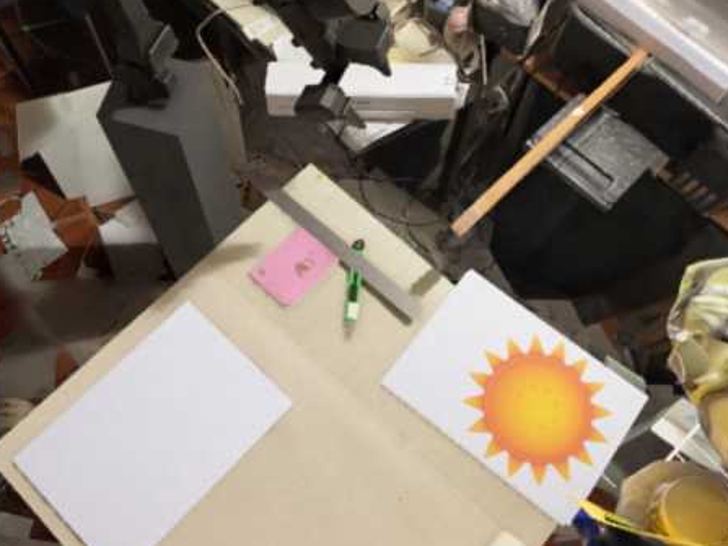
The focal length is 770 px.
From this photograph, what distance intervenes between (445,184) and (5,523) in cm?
131.7

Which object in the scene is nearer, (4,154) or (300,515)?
(300,515)

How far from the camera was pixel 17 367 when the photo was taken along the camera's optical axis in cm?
190.2

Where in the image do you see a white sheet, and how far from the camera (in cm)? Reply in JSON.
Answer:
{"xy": [121, 445], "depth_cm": 104.8}

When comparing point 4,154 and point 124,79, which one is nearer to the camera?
point 124,79

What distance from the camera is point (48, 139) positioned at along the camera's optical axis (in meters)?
1.834

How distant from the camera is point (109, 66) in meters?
2.229

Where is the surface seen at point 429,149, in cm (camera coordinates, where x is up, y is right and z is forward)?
(35.0, 18.5, 217.2)

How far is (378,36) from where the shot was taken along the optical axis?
900 millimetres

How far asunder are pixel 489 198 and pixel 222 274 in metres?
0.404

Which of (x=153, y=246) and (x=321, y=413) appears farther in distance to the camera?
(x=153, y=246)

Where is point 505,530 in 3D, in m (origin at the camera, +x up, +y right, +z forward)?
(-0.335, 0.185, 1.031)

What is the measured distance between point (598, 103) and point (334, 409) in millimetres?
595

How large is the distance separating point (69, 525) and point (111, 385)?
182 millimetres

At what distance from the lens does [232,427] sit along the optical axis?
1062mm

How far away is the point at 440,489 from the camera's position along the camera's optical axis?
3.429 ft

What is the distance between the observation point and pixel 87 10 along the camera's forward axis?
7.537 feet

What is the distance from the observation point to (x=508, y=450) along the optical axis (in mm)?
1064

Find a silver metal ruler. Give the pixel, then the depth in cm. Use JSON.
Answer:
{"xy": [401, 302], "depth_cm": 112.5}
